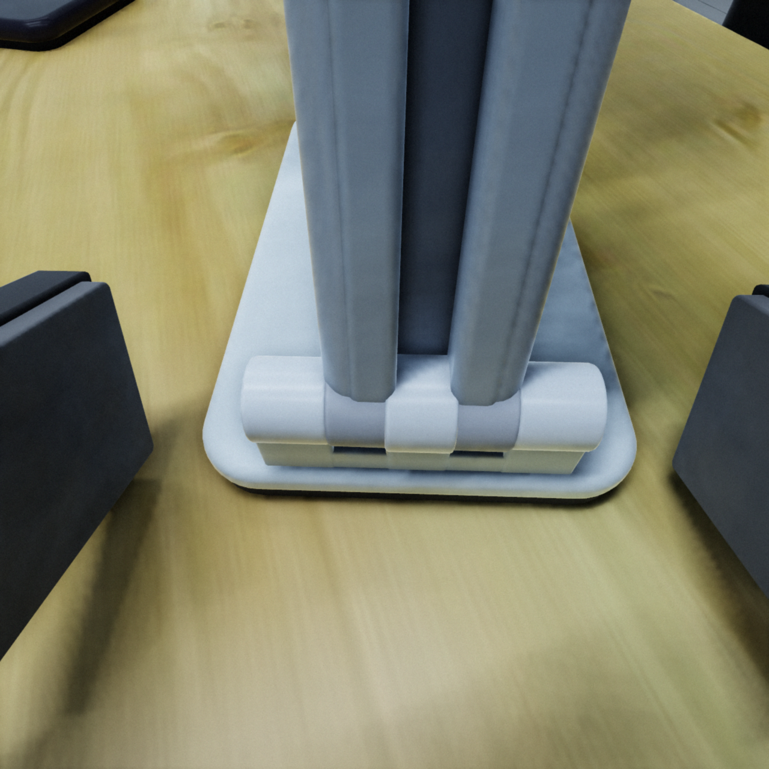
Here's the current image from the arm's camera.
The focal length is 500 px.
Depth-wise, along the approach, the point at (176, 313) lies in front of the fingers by three centimetres.
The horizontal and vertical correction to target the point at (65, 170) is nine centimetres left and two centimetres up.
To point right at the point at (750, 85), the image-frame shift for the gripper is up.
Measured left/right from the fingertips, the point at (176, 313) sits five centimetres left.
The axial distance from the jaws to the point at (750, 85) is thirteen centimetres.
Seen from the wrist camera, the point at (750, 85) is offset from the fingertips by eleven centimetres right.
